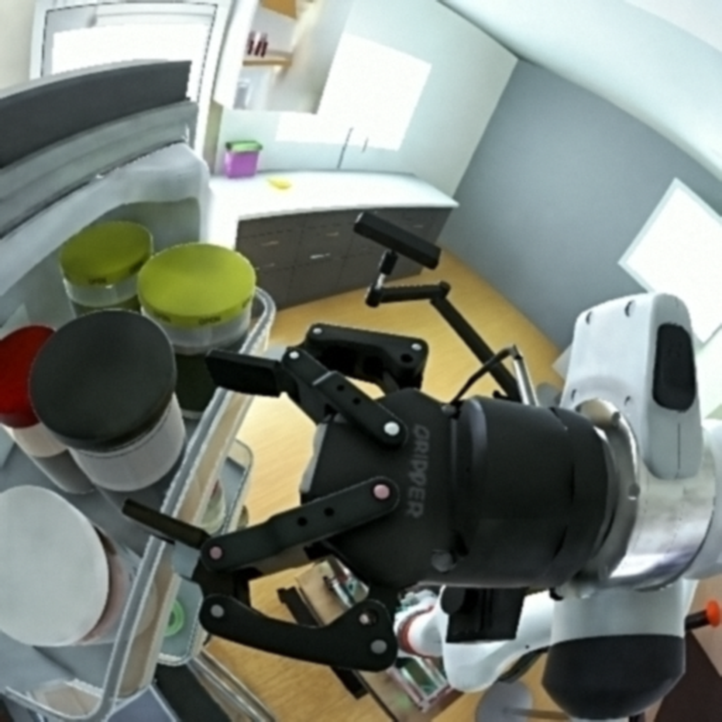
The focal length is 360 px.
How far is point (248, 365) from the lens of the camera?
0.156 meters

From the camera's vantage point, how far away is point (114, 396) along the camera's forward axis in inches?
4.40

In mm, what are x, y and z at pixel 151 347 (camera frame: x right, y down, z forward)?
(-88, -6, 132)

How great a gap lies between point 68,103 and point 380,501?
25.5 cm

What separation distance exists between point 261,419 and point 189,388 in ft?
5.893

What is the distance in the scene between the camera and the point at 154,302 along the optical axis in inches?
7.68

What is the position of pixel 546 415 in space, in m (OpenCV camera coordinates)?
(0.066, 0.019, 0.114)

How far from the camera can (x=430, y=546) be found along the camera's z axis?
102mm

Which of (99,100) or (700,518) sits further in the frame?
(99,100)

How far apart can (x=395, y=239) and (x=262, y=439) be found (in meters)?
1.540

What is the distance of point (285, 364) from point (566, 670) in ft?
0.771

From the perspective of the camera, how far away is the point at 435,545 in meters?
0.102

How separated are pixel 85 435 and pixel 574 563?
6.83 inches

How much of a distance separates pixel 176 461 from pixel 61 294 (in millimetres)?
232

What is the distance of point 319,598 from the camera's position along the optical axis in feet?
2.728

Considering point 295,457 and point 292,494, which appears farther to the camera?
point 295,457

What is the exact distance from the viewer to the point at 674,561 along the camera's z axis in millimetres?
80

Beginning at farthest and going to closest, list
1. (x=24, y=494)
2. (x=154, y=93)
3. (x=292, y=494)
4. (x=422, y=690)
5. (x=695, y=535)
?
(x=292, y=494)
(x=422, y=690)
(x=154, y=93)
(x=24, y=494)
(x=695, y=535)

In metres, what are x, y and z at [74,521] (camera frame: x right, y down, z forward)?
(-0.122, 0.068, 0.106)

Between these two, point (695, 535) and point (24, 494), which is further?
point (24, 494)

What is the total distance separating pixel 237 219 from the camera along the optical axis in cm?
171.5

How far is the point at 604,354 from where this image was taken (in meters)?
0.121

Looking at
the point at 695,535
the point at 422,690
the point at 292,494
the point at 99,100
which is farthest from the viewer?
the point at 292,494
